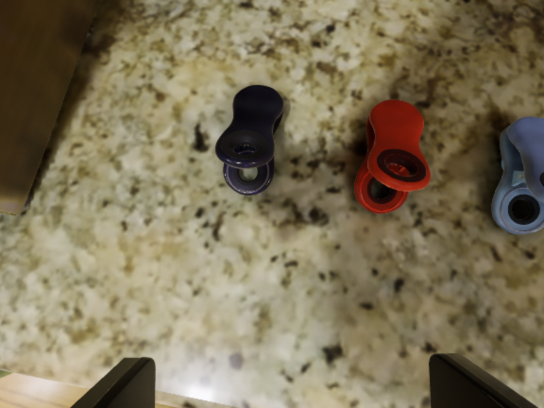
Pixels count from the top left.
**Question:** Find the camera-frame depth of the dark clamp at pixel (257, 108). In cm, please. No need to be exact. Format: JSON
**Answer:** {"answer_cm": 18}

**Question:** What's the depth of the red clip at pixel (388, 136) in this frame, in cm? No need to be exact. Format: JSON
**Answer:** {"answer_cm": 17}

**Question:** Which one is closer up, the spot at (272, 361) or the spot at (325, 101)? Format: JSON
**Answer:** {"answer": "spot at (272, 361)"}

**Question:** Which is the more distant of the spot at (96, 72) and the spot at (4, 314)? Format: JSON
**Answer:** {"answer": "spot at (96, 72)"}

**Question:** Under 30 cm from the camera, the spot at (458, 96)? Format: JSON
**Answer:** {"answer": true}

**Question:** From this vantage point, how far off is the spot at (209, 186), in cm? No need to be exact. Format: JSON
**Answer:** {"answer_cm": 19}

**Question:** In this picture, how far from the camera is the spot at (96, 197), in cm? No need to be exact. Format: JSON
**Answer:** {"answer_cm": 19}

